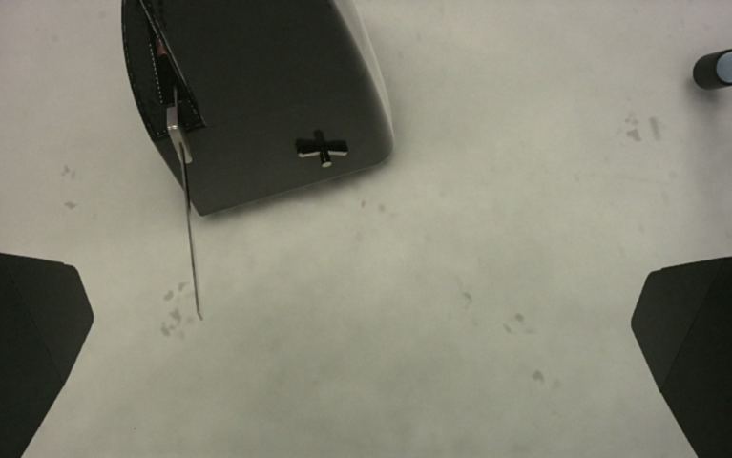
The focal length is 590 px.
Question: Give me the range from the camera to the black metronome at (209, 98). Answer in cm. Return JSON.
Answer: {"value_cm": 20.8}

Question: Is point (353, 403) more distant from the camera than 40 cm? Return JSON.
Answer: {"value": false}

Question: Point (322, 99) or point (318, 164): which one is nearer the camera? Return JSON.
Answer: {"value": "point (322, 99)"}

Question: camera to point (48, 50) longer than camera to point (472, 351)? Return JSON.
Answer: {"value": true}

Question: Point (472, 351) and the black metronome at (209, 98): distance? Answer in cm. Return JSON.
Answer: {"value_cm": 14.8}

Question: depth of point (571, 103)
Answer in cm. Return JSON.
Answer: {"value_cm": 28.5}

